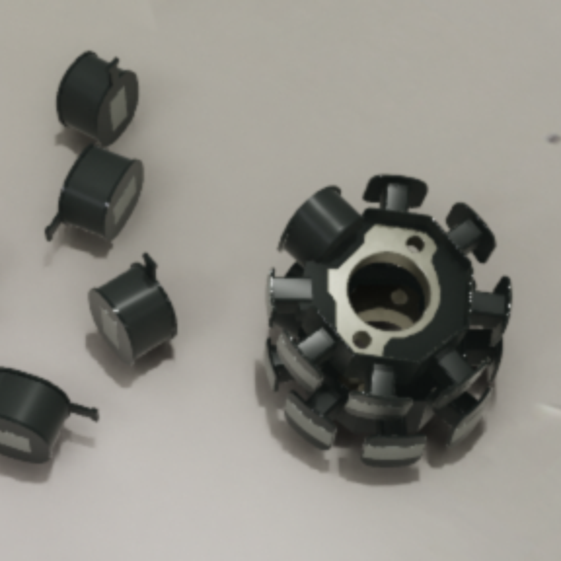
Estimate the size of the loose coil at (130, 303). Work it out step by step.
Real size ≈ 3.0 cm
Opposite edges: (115, 277), (157, 346)
Apparent size = √((157 − 115)² + (346 − 277)²) = 81 px
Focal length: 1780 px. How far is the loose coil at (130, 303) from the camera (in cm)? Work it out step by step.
Distance = focal length × real size ÷ apparent size = 1780 × 3.0 ÷ 81 = 65.9 cm
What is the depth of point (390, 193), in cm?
63.8
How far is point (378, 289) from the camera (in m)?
0.66
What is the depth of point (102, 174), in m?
0.68
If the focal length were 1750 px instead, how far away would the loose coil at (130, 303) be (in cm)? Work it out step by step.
Distance = focal length × real size ÷ apparent size = 1750 × 3.0 ÷ 81 = 64.8 cm
